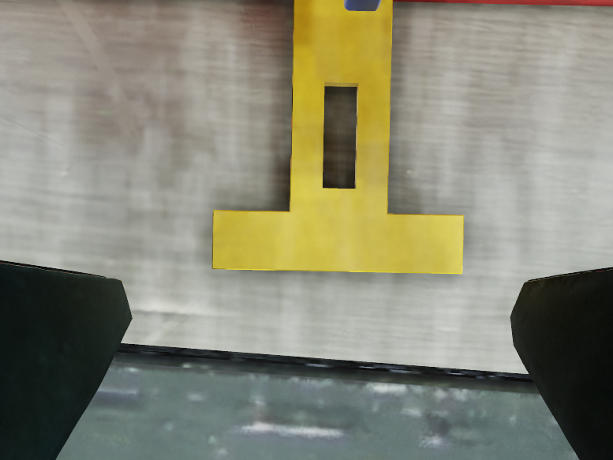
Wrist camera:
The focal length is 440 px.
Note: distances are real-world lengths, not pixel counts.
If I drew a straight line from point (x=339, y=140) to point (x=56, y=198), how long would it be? about 3.8 in
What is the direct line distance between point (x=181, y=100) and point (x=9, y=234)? about 2.9 in
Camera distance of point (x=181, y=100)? about 5.7 in
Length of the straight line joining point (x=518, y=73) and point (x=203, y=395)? about 5.9 in
